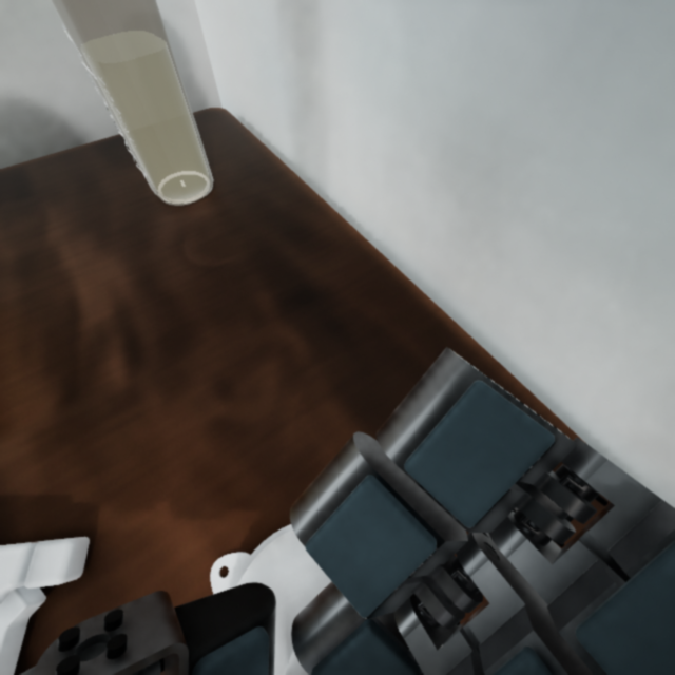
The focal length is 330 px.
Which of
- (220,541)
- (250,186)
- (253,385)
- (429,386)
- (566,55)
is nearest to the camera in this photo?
(429,386)

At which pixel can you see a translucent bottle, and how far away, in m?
(158, 137), 0.231 m

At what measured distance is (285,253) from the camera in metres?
0.253

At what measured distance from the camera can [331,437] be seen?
0.180m

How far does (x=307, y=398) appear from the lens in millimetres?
192

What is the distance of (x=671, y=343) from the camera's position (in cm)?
13.3

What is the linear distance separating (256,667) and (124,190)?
344mm

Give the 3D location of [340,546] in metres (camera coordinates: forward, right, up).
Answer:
(0.067, 0.001, -0.043)

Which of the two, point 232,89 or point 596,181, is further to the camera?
point 232,89

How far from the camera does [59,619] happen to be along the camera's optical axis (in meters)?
0.139

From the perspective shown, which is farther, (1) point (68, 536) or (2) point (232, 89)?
(2) point (232, 89)

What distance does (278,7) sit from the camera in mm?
229

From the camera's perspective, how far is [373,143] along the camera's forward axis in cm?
21.8

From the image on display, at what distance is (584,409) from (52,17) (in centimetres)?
51.2

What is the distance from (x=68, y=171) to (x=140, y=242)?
134 millimetres

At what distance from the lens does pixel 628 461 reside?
0.582ft

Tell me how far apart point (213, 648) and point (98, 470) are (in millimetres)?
132

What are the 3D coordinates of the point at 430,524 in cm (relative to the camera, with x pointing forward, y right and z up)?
(6.4, 1.8, -3.7)
